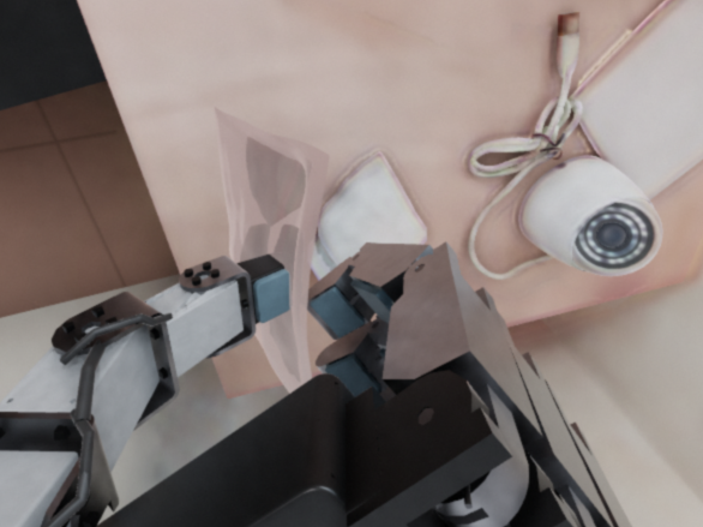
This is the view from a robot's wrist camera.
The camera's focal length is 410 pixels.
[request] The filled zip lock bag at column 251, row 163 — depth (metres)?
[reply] Its depth is about 0.190 m.
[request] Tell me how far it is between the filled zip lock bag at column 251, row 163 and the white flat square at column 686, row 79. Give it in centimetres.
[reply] 35.6 cm
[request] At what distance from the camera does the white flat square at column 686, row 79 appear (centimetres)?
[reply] It's about 31.9 cm away.
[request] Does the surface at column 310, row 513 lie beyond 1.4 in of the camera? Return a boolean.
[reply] True
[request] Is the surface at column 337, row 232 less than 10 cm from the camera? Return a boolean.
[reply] False
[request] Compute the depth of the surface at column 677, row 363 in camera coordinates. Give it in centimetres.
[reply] 57.0 cm.
